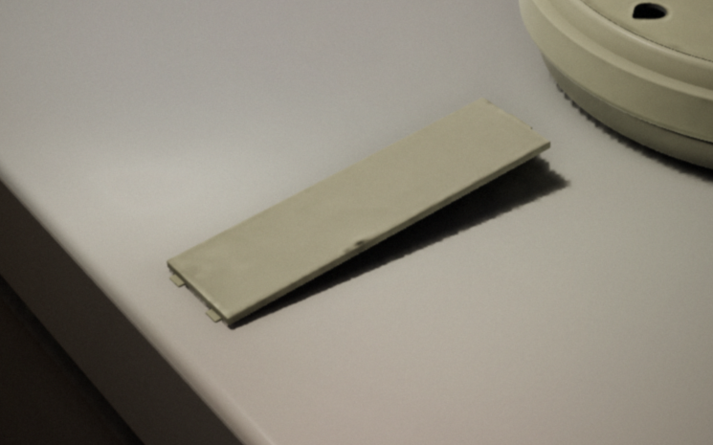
camera depth of the battery cover located at [336, 204]:
397mm
measured depth of the point at [457, 150]:
412mm
the point at [133, 266] z-depth:
385mm
